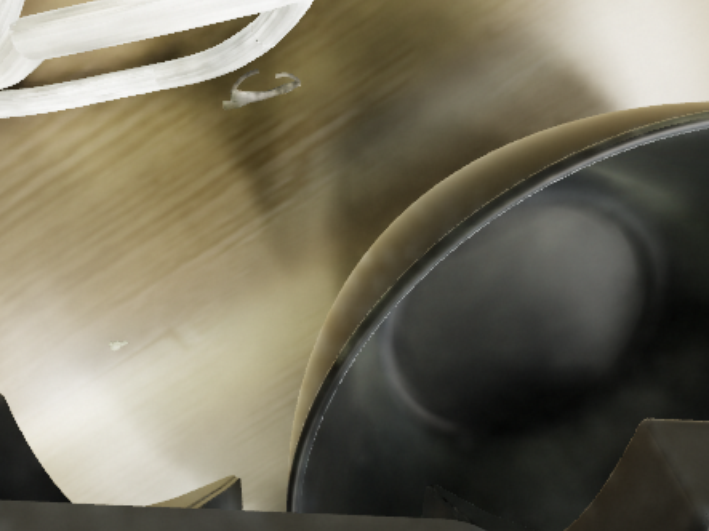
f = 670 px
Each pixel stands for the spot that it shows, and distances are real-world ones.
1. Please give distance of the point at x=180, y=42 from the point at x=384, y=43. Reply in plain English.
Straight-line distance, the point at x=180, y=42 to the point at x=384, y=43: 5.2 cm.
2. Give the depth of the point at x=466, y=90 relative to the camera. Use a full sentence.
The depth of the point at x=466, y=90 is 18.3 cm.
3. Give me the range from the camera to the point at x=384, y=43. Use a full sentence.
The camera is separated from the point at x=384, y=43 by 17.3 cm.
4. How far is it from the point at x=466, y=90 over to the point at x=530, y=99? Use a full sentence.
The Euclidean distance from the point at x=466, y=90 to the point at x=530, y=99 measures 1.9 cm.
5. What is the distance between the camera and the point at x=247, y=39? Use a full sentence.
The point at x=247, y=39 is at a depth of 13.6 cm.
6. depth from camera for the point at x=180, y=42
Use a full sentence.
The picture puts the point at x=180, y=42 at a depth of 16.4 cm.
